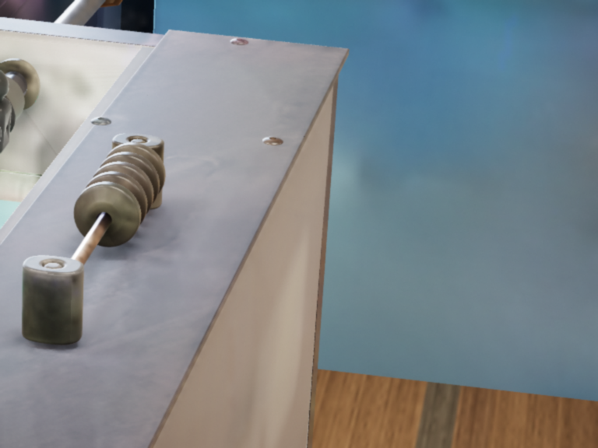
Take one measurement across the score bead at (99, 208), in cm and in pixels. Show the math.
Physical size ≈ 3.1 cm
Opposite edges: (78, 196), (136, 231)
Size in pixels = √((136 − 78)² + (231 − 196)²) = 68 px
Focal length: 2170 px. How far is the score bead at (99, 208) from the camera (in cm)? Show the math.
Depth = focal length × physical size / size in pixels = 2170 × 3.1 / 68 = 98.9 cm
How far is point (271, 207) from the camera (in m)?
1.065
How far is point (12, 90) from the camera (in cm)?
128.3
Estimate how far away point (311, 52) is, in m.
1.296
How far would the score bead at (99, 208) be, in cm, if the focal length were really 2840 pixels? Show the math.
Depth = focal length × physical size / size in pixels = 2840 × 3.1 / 68 = 129.5 cm
